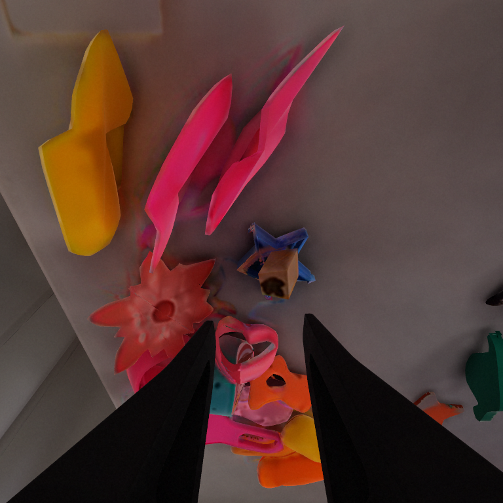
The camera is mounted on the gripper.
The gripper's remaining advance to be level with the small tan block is 0.032m.
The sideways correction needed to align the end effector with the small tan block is 0.011m to the right.
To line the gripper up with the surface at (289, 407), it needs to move 0.027m to the right.
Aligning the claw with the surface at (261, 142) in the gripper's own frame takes 0.001m to the right and 0.066m up.
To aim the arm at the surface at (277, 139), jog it 0.008m to the right and 0.065m up.
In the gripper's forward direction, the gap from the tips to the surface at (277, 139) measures 0.051m.
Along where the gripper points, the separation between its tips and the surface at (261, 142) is 0.036m.
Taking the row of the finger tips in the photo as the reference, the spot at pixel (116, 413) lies below it.
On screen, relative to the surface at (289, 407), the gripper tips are higher.
